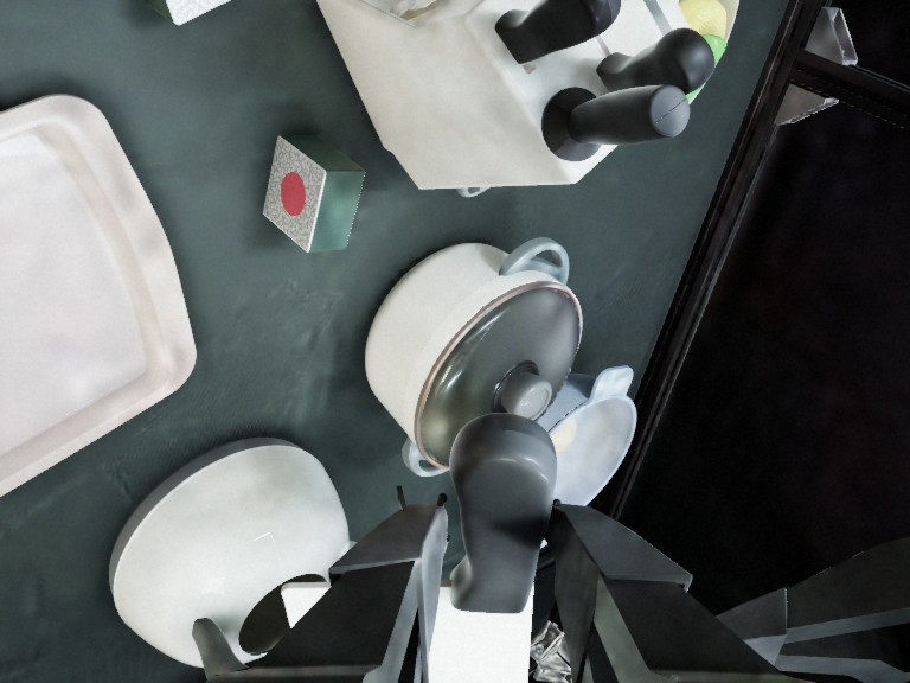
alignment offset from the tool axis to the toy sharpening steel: 39 mm to the right, 50 mm up
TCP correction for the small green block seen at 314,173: 64 mm to the left, 11 mm up
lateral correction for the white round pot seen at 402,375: left
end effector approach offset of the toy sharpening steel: 127 mm
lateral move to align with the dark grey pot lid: 21 mm to the right
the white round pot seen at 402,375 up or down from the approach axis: down
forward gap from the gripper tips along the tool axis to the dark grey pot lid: 284 mm
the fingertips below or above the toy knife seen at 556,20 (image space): below
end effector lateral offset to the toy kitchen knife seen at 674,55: 54 mm to the right
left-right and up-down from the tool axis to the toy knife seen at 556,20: 21 mm to the right, 77 mm up
